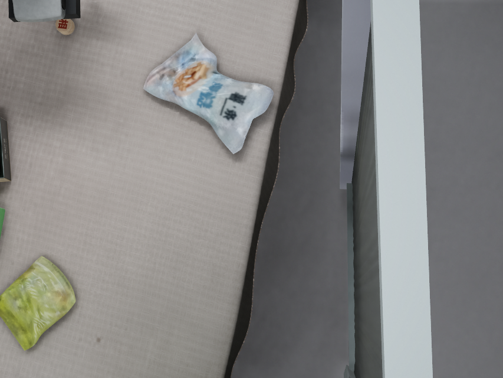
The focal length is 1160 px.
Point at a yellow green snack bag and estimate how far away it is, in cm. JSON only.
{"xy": [51, 296], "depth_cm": 166.6}
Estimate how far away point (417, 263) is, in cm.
59.3
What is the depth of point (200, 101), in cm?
165.4
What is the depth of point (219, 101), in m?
1.652
